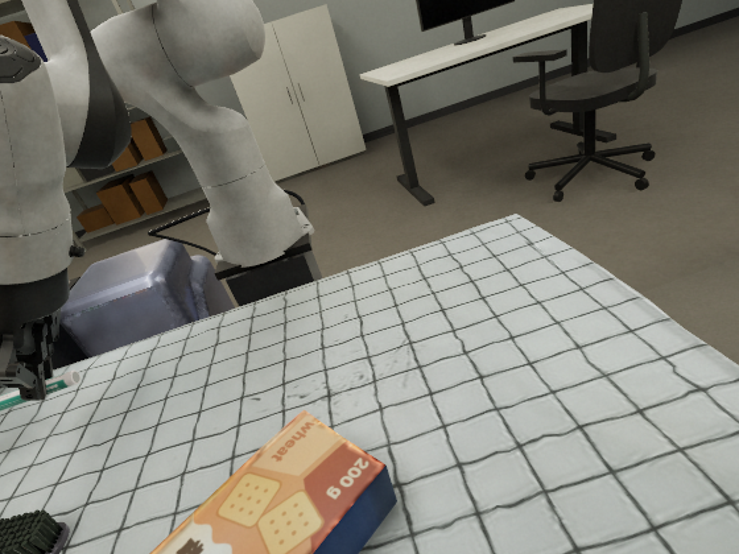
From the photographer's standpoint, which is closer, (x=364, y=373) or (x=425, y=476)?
(x=425, y=476)

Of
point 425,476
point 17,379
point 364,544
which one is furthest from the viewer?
point 17,379

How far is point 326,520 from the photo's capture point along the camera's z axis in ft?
0.87

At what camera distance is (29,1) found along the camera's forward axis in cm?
40.3

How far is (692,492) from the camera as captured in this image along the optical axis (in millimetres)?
270

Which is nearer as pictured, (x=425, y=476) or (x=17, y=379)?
(x=425, y=476)

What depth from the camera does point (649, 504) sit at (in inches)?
10.70

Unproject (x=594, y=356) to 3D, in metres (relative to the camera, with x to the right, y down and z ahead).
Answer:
(0.198, 0.072, 0.381)

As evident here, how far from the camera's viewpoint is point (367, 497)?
0.916 feet

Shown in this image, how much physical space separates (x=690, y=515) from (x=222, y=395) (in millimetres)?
414

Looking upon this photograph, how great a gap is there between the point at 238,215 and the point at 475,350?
17.53 inches

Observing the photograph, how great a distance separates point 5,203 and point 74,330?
52.6 centimetres

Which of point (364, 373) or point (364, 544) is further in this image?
point (364, 373)

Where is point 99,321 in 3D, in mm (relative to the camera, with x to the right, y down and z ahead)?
(-486, 82, 757)

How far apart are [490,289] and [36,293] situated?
17.89 inches

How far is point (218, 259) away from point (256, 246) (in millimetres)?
100

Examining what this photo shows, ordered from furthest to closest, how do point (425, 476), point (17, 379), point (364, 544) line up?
point (17, 379)
point (425, 476)
point (364, 544)

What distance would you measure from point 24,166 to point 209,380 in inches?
11.05

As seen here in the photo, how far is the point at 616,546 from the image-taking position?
0.846 ft

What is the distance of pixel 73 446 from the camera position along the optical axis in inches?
18.14

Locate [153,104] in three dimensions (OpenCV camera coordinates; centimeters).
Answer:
(-30.8, -24.1, 60.3)

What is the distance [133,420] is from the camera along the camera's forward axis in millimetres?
472

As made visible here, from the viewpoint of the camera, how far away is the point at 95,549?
13.60 inches
